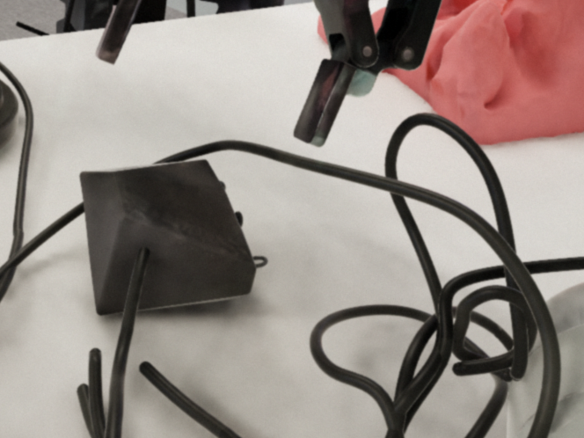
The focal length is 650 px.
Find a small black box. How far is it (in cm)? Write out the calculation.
Position in the image: (169, 205)
Edge pixels: (88, 243), (242, 225)
Size in the image = √((242 − 88)² + (243 − 225)²) = 155 px
Real size ≈ 5.7 cm
Distance from the camera = focal length × real size / size in the image = 650 × 5.7 / 155 = 23.9 cm
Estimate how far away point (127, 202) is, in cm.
22.2
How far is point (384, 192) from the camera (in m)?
0.362
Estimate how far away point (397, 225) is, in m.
0.331
